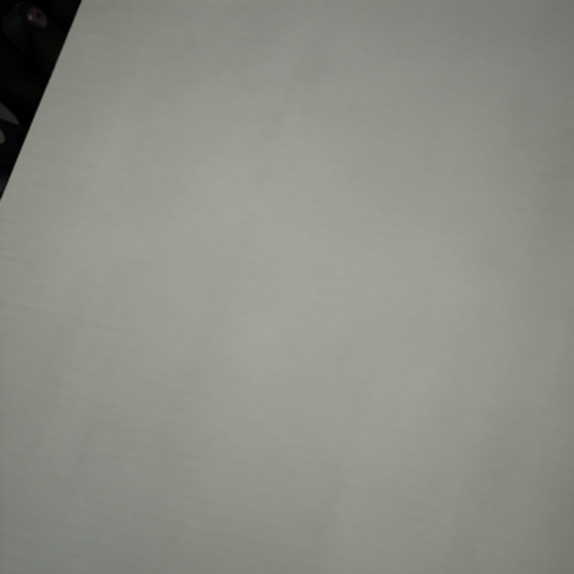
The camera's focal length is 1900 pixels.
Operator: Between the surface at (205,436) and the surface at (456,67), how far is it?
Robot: 10.8 cm
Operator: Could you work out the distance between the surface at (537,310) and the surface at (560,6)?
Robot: 8.3 cm
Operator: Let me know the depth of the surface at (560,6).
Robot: 44.6 cm
